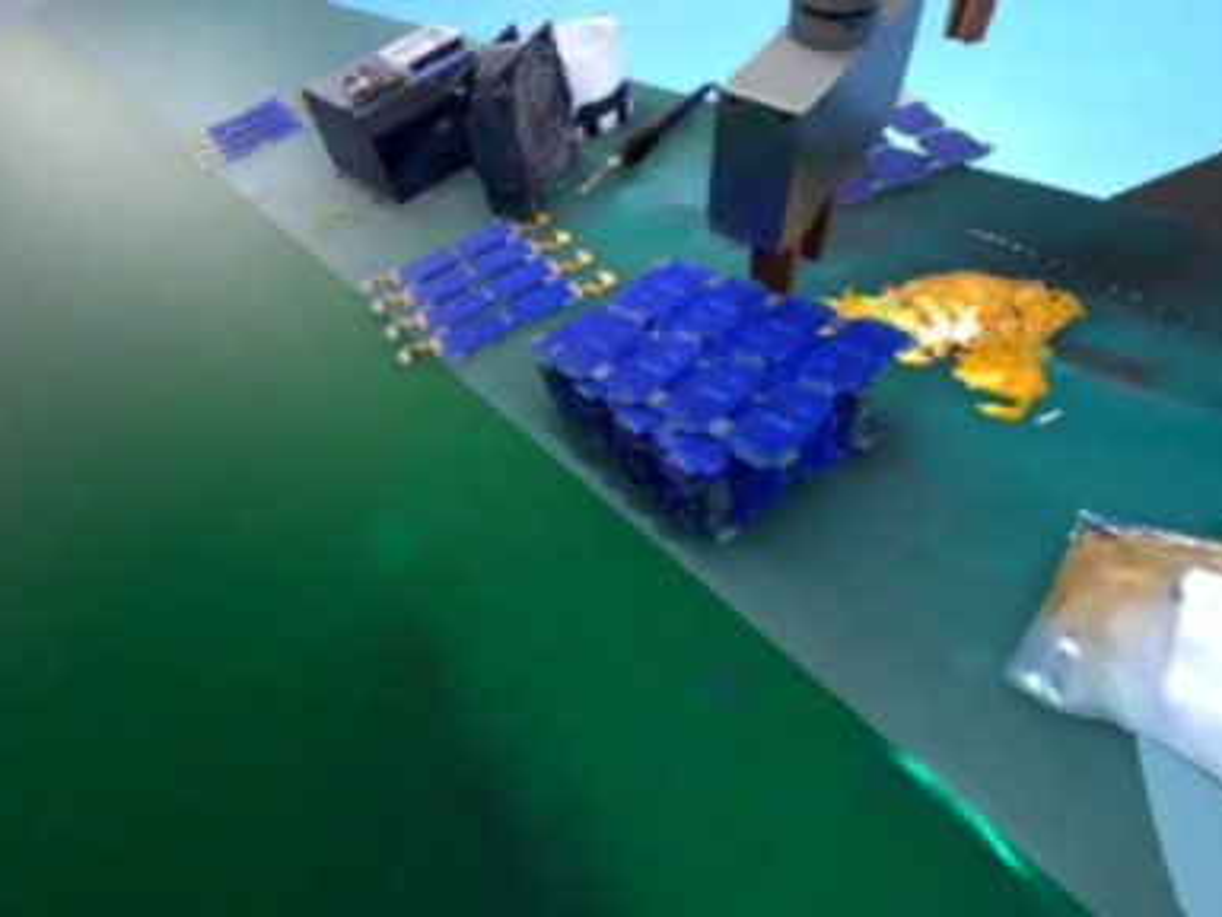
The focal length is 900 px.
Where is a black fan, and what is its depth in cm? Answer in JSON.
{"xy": [523, 141], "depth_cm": 72.4}
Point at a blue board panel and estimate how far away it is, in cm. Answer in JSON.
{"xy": [902, 170], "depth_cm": 65.1}
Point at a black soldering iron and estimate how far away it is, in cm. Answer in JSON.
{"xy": [628, 151], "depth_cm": 76.3}
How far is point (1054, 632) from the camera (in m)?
0.367
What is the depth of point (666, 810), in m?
0.366
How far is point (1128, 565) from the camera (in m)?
0.370
